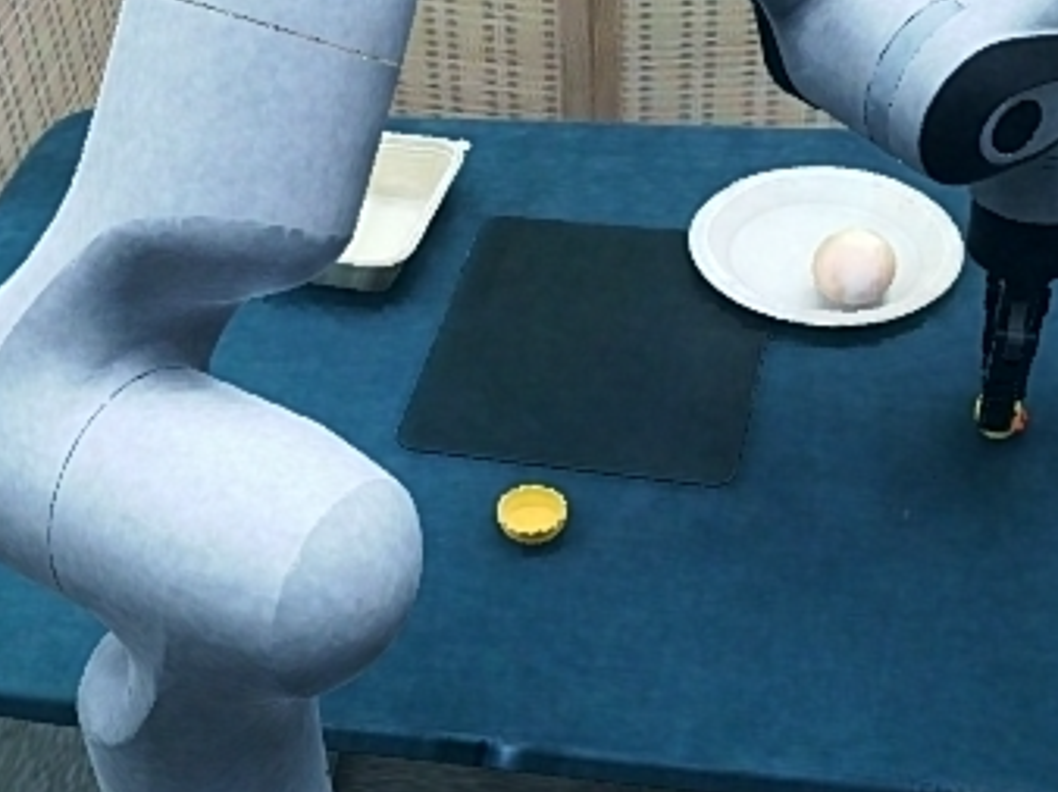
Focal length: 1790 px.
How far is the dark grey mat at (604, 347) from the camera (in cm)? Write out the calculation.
Physical size ≈ 24.5 cm
Edges: (438, 327), (760, 366)
Apparent size = √((760 - 438)² + (366 - 327)²) = 324 px
Distance from the camera = focal length × physical size / apparent size = 1790 × 24.5 / 324 = 135.4 cm
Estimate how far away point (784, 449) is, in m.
1.253
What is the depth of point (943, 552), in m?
1.170
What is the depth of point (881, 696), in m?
1.088
